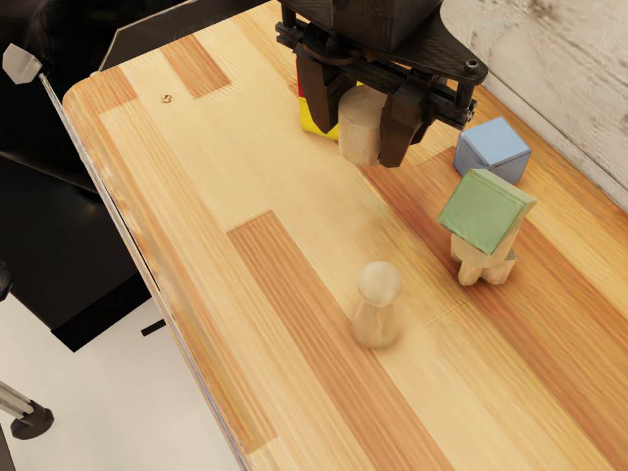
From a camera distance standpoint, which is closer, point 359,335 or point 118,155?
point 359,335

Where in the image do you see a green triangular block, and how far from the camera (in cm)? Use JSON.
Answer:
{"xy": [481, 212], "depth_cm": 25.5}

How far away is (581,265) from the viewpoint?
31.3 centimetres

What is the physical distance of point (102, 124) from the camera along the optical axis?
0.386 m

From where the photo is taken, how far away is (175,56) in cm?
41.8

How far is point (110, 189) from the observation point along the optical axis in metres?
0.357

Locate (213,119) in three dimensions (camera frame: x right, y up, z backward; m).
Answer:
(-0.066, 0.077, -0.384)

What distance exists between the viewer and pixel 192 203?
34.8 cm

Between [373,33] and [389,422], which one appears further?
[389,422]

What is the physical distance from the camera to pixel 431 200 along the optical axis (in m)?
0.341

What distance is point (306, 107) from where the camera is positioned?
35.4cm

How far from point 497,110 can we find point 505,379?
0.180 m

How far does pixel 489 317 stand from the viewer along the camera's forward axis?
300mm

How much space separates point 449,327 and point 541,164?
0.125 meters

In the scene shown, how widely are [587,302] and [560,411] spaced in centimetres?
6.1

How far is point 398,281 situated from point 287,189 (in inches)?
4.77

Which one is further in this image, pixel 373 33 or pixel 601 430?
pixel 601 430

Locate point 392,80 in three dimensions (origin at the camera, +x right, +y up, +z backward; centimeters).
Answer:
(3.3, 6.5, -24.4)
